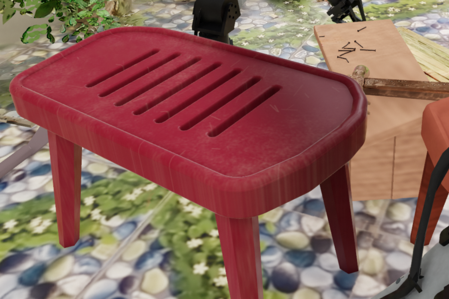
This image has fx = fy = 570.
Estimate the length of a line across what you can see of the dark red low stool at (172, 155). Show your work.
Real span ≈ 49.8 cm
Edges: (20, 116), (352, 203)
Apparent span = √((352 - 20)² + (203 - 116)²) = 343 px
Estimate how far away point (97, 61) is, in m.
0.89
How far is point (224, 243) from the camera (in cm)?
68.6
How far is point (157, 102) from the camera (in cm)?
78.0
